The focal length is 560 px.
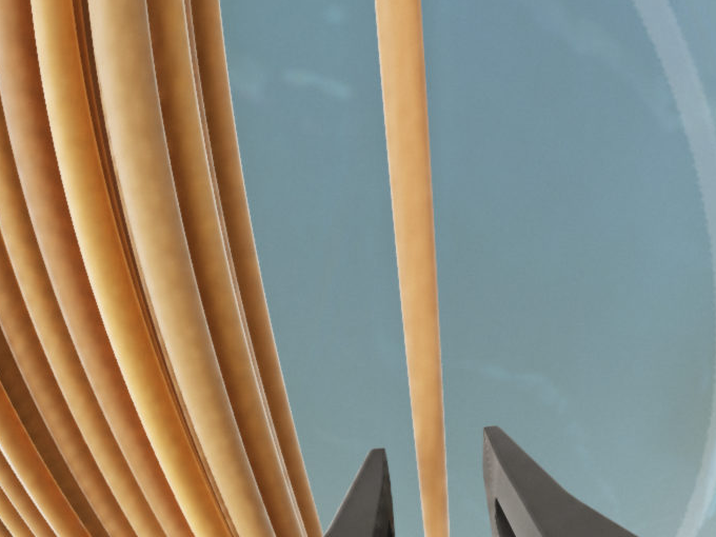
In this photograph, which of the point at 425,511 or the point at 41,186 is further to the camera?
the point at 425,511

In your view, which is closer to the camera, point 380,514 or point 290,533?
point 380,514

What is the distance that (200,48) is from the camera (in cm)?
8.0

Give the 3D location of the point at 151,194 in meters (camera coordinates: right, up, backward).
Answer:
(-0.026, 0.009, -0.066)

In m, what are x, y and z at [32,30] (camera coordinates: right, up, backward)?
(-0.047, 0.034, -0.065)

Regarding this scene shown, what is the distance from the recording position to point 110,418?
3.59 inches

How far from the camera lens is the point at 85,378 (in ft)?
0.30

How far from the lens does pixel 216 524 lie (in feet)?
0.31

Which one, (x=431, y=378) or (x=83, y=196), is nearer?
(x=83, y=196)

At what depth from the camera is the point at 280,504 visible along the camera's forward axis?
0.329 feet

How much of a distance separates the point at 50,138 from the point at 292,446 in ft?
0.26

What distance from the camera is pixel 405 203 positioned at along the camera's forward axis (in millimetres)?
89

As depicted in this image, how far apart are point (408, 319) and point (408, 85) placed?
0.136 ft

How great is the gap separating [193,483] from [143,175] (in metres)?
0.05

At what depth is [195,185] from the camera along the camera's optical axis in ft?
0.24

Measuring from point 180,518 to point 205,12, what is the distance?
0.315ft

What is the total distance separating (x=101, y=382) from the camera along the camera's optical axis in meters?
0.09
